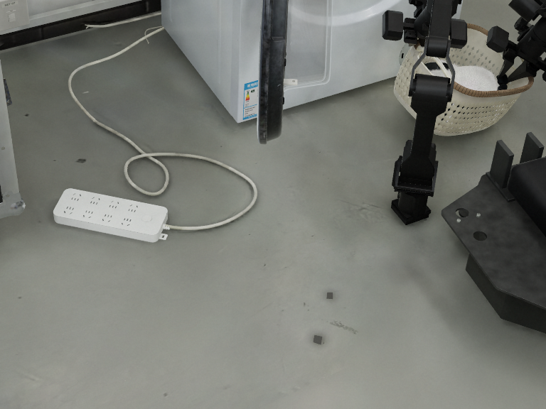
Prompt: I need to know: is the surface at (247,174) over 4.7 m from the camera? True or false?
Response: false

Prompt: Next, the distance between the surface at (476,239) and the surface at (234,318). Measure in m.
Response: 0.50 m

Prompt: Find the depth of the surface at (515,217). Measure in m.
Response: 2.37 m

